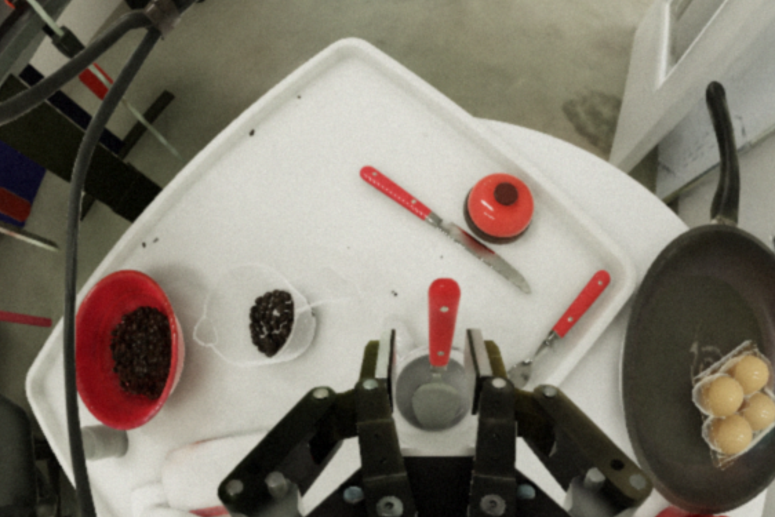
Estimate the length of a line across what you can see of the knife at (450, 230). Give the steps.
Actual size: about 20.5 cm
Endpoints: (361, 168), (529, 285)
Size in the image = sqrt((529 - 361)^2 + (285 - 168)^2) = 205 px
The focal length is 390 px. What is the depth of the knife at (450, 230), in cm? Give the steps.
Depth = focal length * actual size / size in the image = 390 * 20.5 / 205 = 39.0 cm
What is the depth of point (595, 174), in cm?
40.2
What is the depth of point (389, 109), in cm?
40.9
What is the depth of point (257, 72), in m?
1.266
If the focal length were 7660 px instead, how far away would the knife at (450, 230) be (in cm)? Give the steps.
Depth = focal length * actual size / size in the image = 7660 * 20.5 / 205 = 766.0 cm
